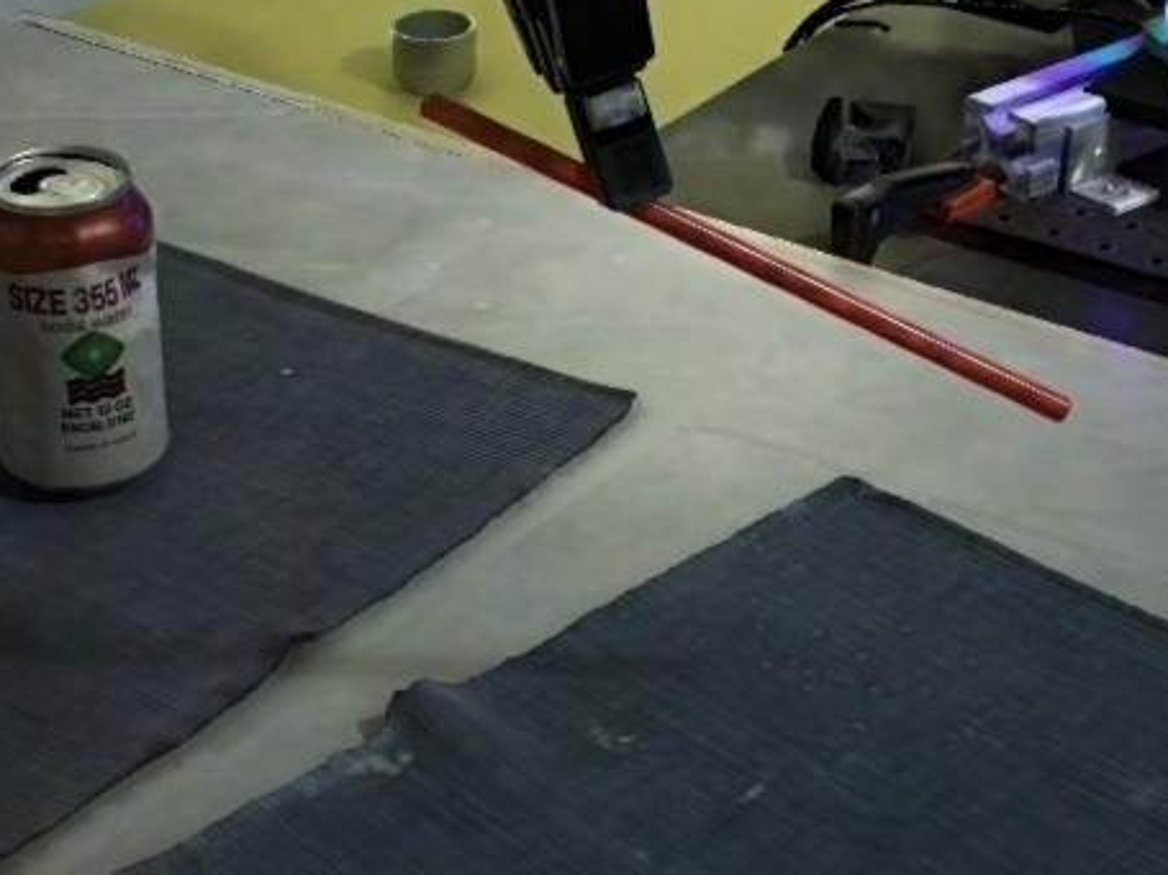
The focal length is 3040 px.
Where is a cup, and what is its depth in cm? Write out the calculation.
Position in the image: (419, 47)
Edge pixels: (392, 52), (477, 52)
Apparent size = 477 - 392 = 85 px
Real size ~ 6.2 cm
Depth = focal length * real size / apparent size = 3040 * 6.2 / 85 = 221.7 cm
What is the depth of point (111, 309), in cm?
111.0
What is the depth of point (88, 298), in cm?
110.3
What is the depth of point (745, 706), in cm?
101.6
